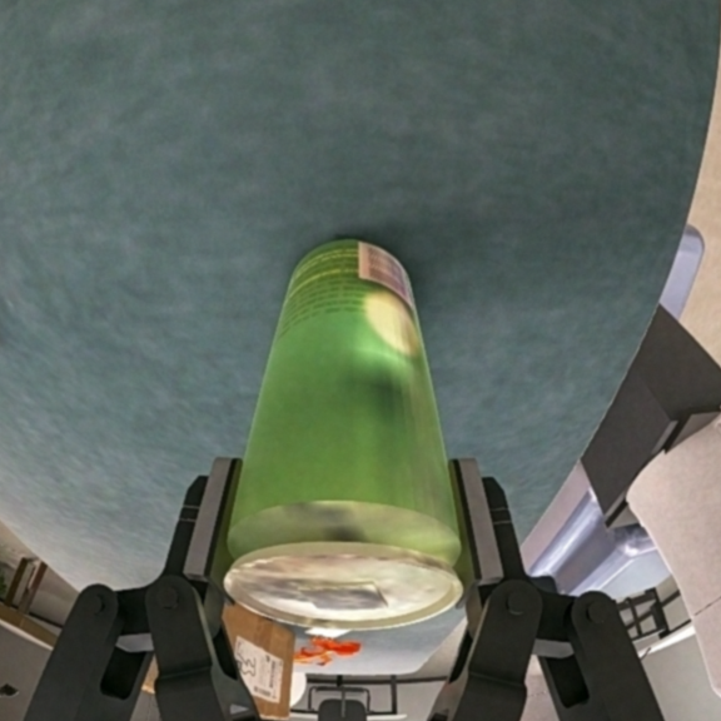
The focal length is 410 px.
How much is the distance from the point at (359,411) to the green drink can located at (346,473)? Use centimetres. 1.8 centimetres.
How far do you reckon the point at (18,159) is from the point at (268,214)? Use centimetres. 14.8 centimetres.
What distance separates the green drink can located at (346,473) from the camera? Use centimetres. 8.0 centimetres.
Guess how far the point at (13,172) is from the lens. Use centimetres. 14.5 centimetres.
